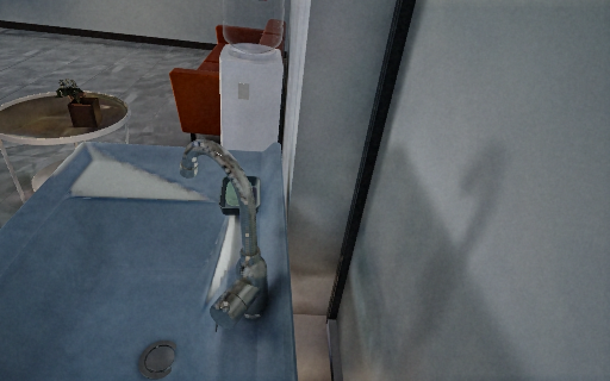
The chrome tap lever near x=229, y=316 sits 476 mm from the camera.
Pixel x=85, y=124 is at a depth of 1746 mm.
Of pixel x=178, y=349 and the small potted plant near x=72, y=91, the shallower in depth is pixel x=178, y=349.
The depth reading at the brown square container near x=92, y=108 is 1712 mm.
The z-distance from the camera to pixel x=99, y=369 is 599 mm.
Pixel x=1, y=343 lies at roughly 536 mm from the camera.
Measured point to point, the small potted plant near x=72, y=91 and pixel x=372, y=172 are 1616 mm apart.
